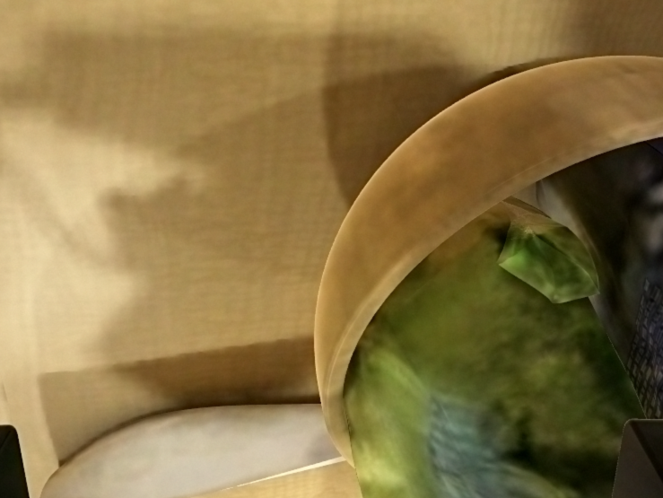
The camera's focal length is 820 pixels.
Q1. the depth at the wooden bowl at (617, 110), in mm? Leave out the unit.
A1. 314

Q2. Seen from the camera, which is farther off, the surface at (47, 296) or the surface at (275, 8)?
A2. surface at (47, 296)

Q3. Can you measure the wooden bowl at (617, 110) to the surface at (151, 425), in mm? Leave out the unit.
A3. 368

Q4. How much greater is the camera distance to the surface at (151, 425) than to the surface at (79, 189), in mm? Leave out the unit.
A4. 121

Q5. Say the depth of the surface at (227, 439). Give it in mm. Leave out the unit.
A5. 542

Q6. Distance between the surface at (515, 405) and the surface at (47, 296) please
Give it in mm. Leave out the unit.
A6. 266

